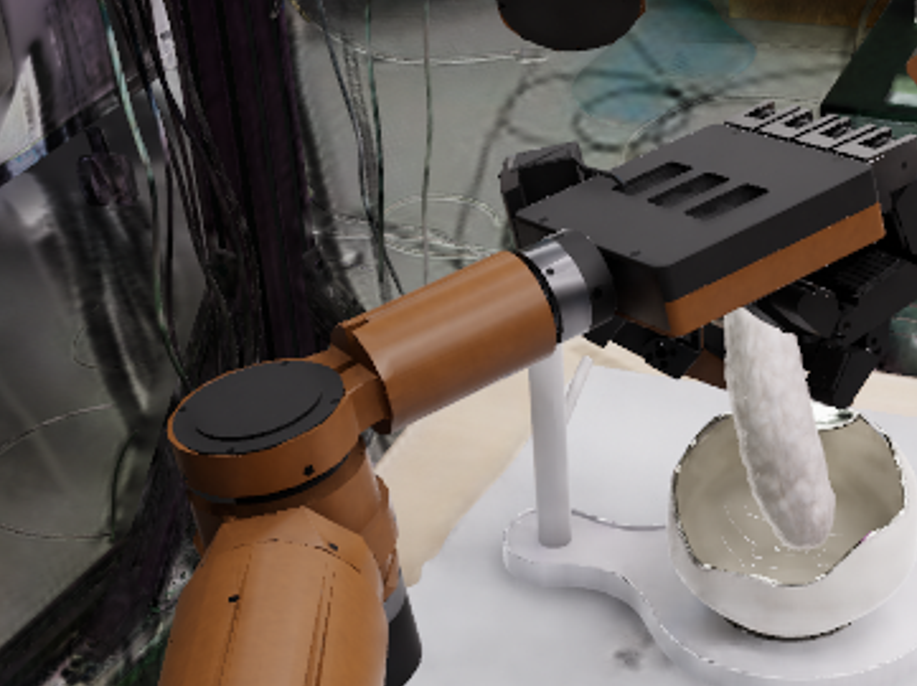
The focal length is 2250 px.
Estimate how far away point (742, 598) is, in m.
1.17
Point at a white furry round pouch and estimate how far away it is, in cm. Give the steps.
Location: (803, 491)
Edge pixels: (738, 436), (815, 419)
Size in pixels = √((815 - 738)² + (436 - 419)²) = 79 px
Actual size ≈ 3.8 cm
Depth = focal length · actual size / size in pixels = 2250 · 3.8 / 79 = 108.2 cm
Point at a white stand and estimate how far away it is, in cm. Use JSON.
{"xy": [549, 557], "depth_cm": 128.4}
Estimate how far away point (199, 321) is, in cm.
231.1
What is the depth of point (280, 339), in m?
2.35
